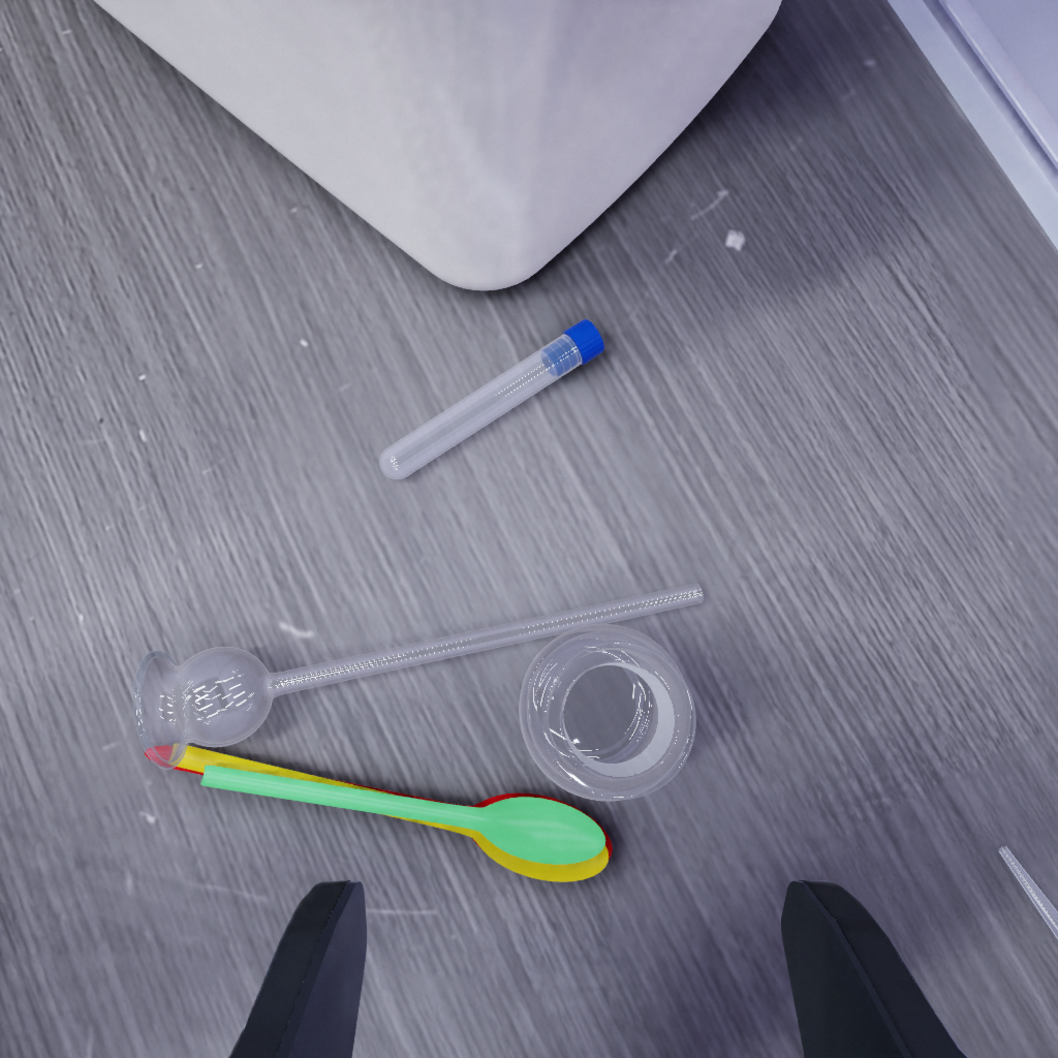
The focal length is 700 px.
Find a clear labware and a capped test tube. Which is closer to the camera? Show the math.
Clear labware: pixel (224, 713), depth ≈ 19.8 cm
Capped test tube: pixel (527, 382), depth ≈ 23.6 cm
Comparison: 19.8 < 23.6
Answer: clear labware
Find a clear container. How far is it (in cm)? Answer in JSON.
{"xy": [604, 694], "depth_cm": 22.1}
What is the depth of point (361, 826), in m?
0.220
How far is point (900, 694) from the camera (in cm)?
22.9
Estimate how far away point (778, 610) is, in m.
0.234
